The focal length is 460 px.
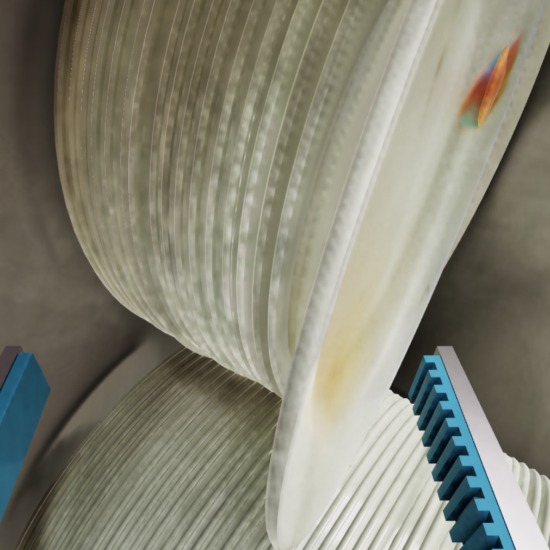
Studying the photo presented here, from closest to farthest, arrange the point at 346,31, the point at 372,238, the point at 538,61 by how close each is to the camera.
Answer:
the point at 346,31, the point at 372,238, the point at 538,61

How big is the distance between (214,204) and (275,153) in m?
0.02

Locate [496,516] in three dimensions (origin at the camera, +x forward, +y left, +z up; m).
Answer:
(0.084, -0.039, -0.042)

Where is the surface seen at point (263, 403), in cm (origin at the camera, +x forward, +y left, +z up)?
(23.3, 0.6, -6.5)

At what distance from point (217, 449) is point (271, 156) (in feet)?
0.50

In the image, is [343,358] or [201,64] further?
[343,358]

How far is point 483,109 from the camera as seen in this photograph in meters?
0.22

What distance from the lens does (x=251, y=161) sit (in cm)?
10.7

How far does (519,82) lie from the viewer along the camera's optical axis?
26.5 centimetres

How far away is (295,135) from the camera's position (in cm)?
10.2

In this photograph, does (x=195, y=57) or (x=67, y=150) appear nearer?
(x=195, y=57)

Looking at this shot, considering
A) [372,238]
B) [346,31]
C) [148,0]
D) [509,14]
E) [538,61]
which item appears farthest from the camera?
[538,61]

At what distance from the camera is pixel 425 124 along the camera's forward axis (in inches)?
6.64

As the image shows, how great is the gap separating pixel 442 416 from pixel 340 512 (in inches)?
4.84

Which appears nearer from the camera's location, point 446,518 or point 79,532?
point 446,518

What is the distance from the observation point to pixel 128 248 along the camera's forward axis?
0.15 m

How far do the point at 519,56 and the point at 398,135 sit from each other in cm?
13.3

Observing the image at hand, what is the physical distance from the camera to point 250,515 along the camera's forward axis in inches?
7.80

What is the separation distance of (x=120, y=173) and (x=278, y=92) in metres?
0.06

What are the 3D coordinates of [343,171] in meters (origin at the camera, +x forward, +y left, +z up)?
(0.093, -0.014, 0.021)

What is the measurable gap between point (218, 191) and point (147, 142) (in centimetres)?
2.6

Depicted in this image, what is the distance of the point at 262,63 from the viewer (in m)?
0.10

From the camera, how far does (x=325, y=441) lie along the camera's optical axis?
0.16m
